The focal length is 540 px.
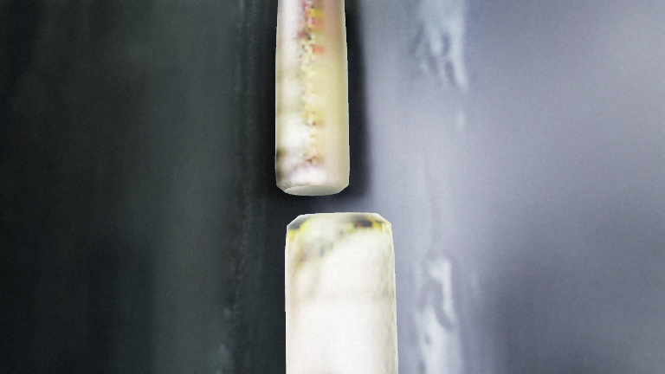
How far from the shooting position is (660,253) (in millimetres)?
142

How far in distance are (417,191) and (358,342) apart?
10.1cm

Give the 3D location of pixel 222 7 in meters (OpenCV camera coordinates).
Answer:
(-0.043, -0.070, 0.214)

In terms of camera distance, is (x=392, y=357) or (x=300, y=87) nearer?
(x=392, y=357)

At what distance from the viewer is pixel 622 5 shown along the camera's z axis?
0.15 meters

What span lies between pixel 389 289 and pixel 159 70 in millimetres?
133

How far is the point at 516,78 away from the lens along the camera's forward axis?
173 mm

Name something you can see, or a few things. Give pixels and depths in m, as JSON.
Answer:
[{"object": "pale cylinder", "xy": [328, 279], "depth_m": 0.099}]

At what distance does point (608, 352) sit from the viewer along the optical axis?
0.498 feet

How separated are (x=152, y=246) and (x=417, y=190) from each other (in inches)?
3.67

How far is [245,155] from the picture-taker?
20.6cm

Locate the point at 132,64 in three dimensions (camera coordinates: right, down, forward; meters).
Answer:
(-0.069, -0.042, 0.188)

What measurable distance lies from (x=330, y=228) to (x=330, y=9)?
0.11 meters

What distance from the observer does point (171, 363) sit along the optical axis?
0.601 feet

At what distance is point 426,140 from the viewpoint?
0.19 metres

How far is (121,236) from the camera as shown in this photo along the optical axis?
0.581 ft

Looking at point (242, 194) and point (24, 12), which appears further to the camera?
point (242, 194)

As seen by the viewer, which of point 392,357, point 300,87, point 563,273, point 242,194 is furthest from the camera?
point 242,194
